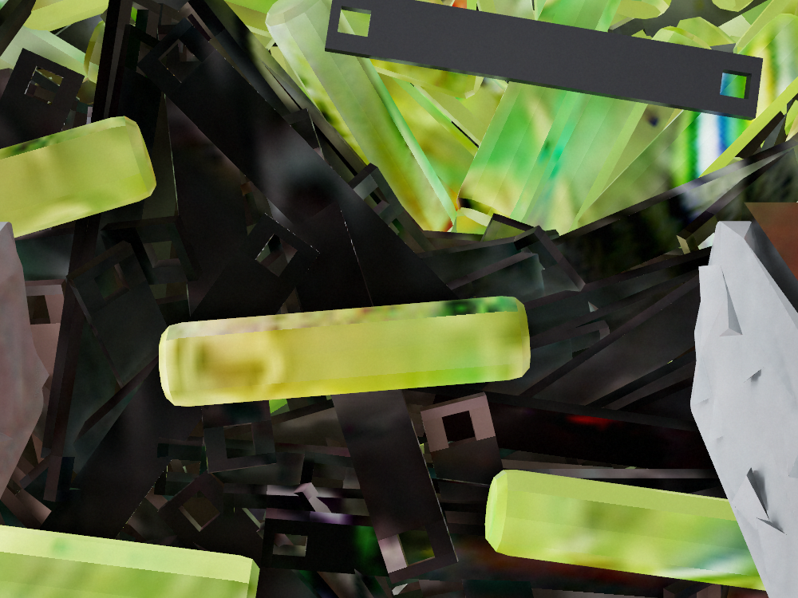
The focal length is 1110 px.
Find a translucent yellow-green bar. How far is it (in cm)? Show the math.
Pixel: (448, 344)
Edge pixels: (158, 366), (529, 336)
Apparent size = √((529 - 158)² + (366 - 336)²) = 372 px
True size ≈ 3.8 cm
Distance = focal length × true size / apparent size = 1110 × 3.8 / 372 = 11.3 cm
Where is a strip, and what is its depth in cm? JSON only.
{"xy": [543, 54], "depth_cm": 13.4}
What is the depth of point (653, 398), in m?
0.131
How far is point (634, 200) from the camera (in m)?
0.139
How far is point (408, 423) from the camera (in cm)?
12.1
